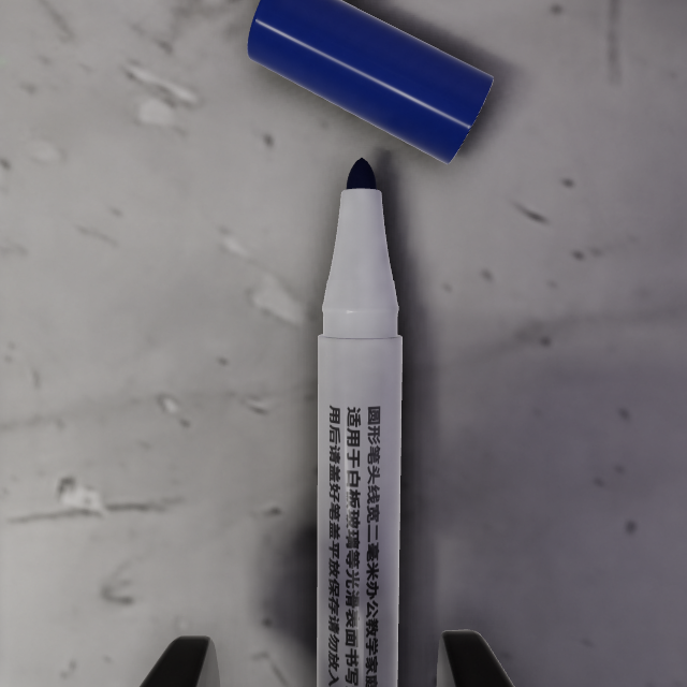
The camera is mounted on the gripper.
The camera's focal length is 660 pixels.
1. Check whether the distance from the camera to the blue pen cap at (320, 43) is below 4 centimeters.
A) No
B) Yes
A) No
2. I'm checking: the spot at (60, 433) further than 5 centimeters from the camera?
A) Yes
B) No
A) Yes
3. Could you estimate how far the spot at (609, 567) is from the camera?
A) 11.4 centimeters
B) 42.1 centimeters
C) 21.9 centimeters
A) 11.4 centimeters
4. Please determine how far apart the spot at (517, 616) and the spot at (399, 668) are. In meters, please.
0.022 meters.
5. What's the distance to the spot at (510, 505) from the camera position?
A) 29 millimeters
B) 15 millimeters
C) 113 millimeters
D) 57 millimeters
C) 113 millimeters
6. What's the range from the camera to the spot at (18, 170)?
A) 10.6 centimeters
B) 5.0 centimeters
A) 10.6 centimeters
